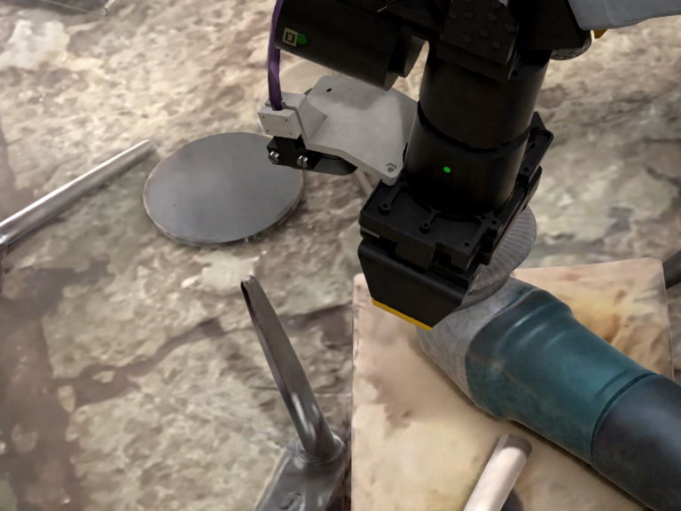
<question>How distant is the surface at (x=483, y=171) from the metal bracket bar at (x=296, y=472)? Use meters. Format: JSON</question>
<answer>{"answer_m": 0.40}</answer>
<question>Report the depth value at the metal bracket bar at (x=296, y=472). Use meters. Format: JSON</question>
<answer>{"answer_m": 1.47}</answer>
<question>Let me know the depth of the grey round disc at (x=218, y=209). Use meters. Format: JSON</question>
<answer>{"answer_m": 1.67}</answer>
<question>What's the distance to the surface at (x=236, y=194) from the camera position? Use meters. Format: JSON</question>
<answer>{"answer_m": 1.68}</answer>
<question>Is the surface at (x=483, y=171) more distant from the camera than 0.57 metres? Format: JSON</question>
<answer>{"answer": true}</answer>
